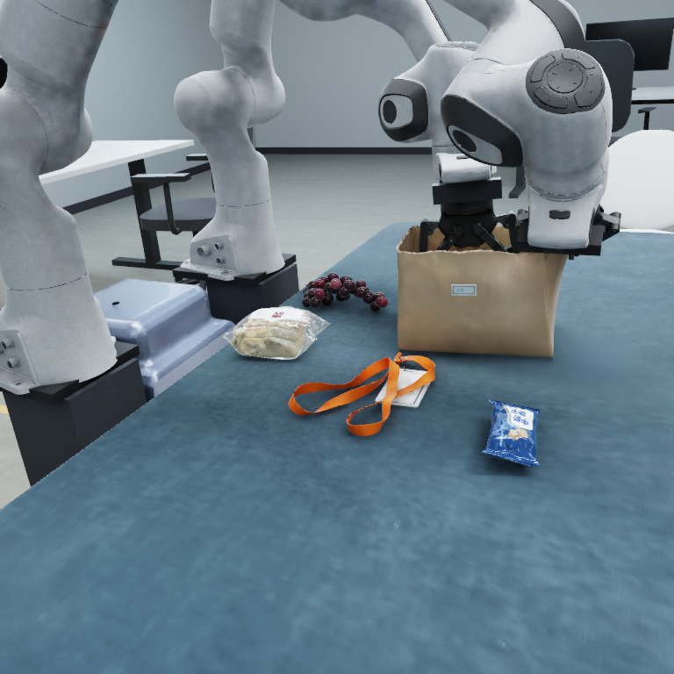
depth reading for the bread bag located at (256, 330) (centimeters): 97.2
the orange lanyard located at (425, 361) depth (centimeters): 92.1
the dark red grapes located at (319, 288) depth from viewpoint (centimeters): 116.5
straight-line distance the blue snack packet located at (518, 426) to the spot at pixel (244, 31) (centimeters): 84.1
